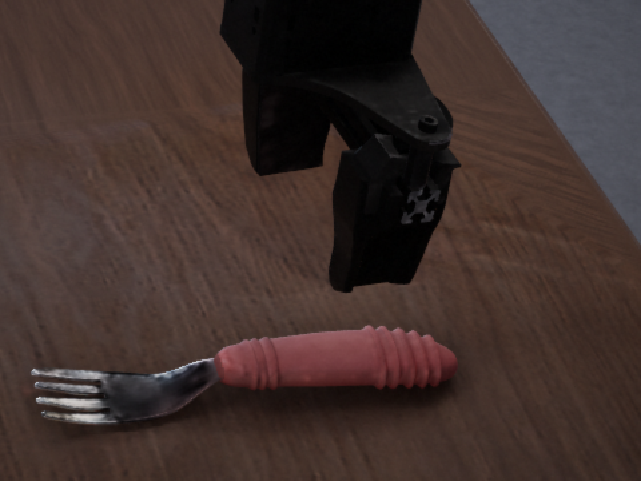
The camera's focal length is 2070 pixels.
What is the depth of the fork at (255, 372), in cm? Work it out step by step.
True span ≈ 13.3 cm
Edges: (36, 399), (449, 350)
Span in the image = √((449 − 36)² + (399 − 350)²) = 416 px
Depth = focal length × true span / span in the image = 2070 × 13.3 / 416 = 66.2 cm
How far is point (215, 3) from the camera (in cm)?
84.9
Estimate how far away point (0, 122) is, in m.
0.765
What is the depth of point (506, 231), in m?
0.740
